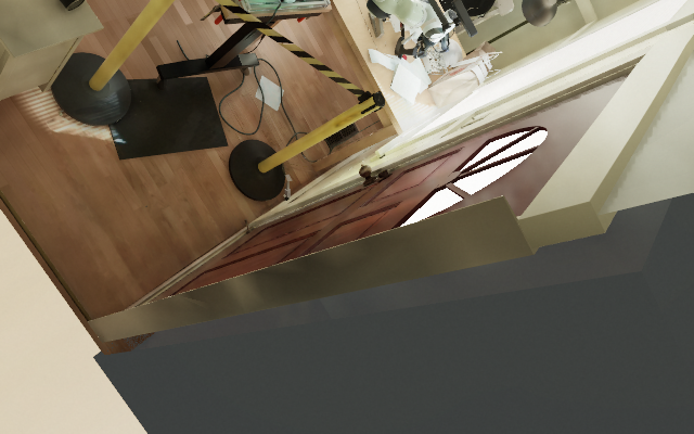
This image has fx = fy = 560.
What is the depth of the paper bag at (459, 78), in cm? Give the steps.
Physical span ≈ 37.3 cm
Edge pixels: (432, 97), (491, 58)
Apparent span = √((491 - 432)² + (97 - 58)²) = 71 px
Depth = focal length × physical span / apparent span = 560 × 37.3 / 71 = 294.2 cm
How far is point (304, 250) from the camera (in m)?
1.72
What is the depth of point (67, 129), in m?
2.52
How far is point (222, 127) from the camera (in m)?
3.06
